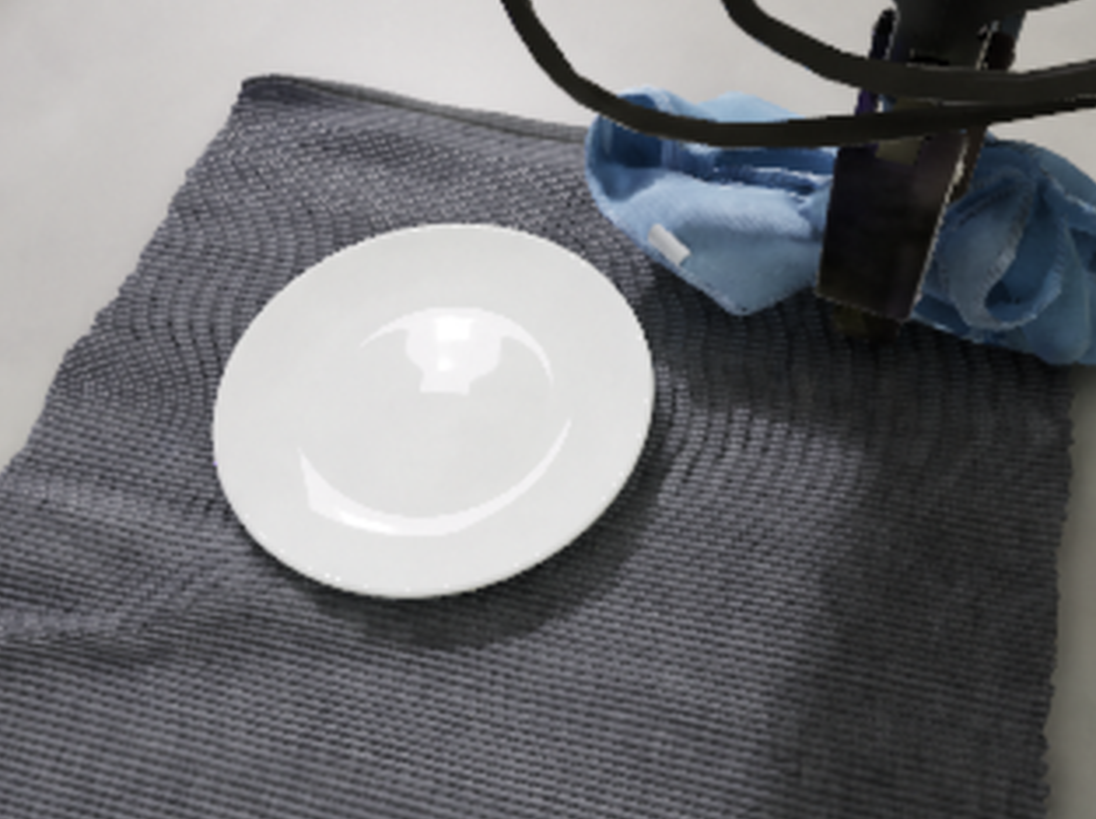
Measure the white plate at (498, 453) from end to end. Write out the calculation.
Real size ≈ 13.9 cm
Opposite edges: (213, 411), (651, 411)
Size in the image = 651 − 213 = 438 px
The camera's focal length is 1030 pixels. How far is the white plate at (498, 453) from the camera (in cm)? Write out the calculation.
Distance = focal length × real size ÷ size in the image = 1030 × 13.9 ÷ 438 = 32.7 cm
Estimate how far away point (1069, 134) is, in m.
0.399
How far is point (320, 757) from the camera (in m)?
0.281
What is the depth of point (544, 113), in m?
0.413
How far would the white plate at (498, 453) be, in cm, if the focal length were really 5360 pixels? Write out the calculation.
Distance = focal length × real size ÷ size in the image = 5360 × 13.9 ÷ 438 = 170.1 cm
